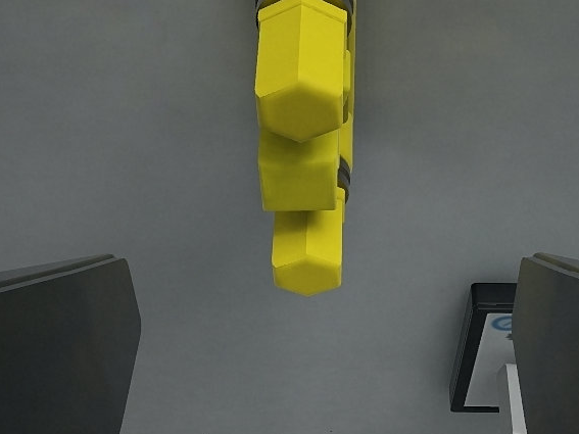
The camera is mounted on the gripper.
Compare the depth of point (488, 421) and point (80, 0); which is closer to the camera?
(1) point (80, 0)
(2) point (488, 421)
1

Compare the depth of point (394, 173) and point (306, 399); which is closer to the camera?
(1) point (306, 399)
(2) point (394, 173)
2

Compare the depth of point (159, 212) and point (324, 114); which is closer to the camera?
(1) point (159, 212)
(2) point (324, 114)
2

Length of the straight line joining point (488, 421) and point (159, 212)?
(1) 21.8 cm
(2) 40.4 cm
(3) 11.8 cm
3

what is distance of point (87, 332) to the camera
(1) 9.0 cm
(2) 2.7 cm
(3) 5.0 cm
1

Please give distance of point (394, 173) from point (87, 332).
(1) 8.8 cm
(2) 23.7 cm
(3) 14.5 cm
(4) 5.4 cm
1

